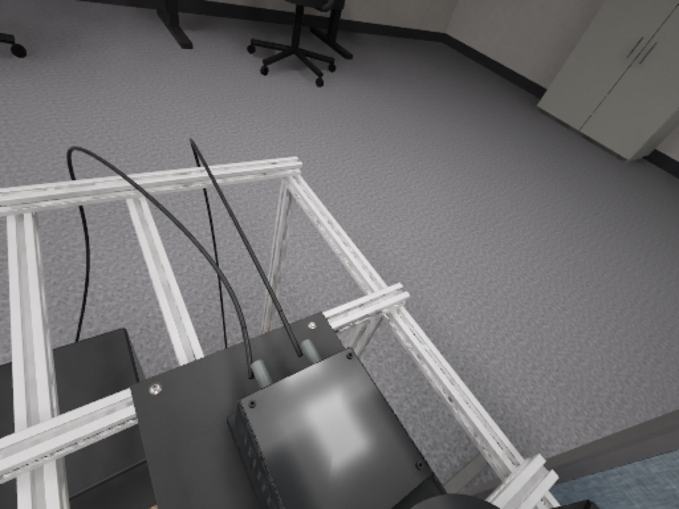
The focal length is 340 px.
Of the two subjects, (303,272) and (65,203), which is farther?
(303,272)

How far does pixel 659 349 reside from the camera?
130.9 cm

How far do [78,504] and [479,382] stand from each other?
3.148 ft

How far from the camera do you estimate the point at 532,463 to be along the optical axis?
27.5cm

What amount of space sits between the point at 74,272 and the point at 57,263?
60 mm

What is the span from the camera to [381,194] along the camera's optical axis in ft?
5.200

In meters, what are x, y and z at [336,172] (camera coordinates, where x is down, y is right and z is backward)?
(-0.391, -0.016, -1.617)

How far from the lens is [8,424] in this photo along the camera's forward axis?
0.412m

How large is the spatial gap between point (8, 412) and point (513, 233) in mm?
1759

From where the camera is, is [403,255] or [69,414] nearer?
[69,414]

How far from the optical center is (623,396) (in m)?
1.109

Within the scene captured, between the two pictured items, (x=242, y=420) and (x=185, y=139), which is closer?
(x=242, y=420)

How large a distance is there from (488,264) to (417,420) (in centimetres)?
78.1

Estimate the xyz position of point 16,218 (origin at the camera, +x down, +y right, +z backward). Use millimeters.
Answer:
(-38, -332, -347)

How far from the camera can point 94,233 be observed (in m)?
1.053

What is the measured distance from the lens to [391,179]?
5.568 ft

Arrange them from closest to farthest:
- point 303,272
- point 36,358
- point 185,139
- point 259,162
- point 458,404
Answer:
point 36,358 → point 458,404 → point 259,162 → point 303,272 → point 185,139

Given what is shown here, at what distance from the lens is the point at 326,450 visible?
0.654ft

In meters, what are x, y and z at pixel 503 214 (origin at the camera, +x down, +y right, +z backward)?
(-0.207, 0.837, -1.726)

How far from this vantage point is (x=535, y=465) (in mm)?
274

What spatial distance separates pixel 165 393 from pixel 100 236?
3.376 ft

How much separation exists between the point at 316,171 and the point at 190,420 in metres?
1.440

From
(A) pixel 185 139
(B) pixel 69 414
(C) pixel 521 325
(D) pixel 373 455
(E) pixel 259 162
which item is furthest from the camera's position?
(A) pixel 185 139
